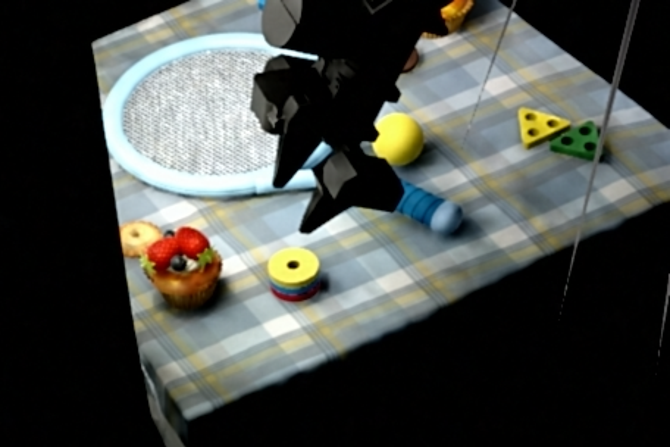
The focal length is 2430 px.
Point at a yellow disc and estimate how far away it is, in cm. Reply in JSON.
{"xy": [279, 278], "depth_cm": 209.8}
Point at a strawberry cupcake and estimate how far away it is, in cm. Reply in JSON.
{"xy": [182, 272], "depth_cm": 208.4}
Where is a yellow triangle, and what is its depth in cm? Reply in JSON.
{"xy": [532, 127], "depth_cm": 223.8}
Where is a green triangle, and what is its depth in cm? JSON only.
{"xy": [582, 144], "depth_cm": 221.5}
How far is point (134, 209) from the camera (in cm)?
221.4
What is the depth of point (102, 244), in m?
1.79
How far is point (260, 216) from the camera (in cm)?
219.3
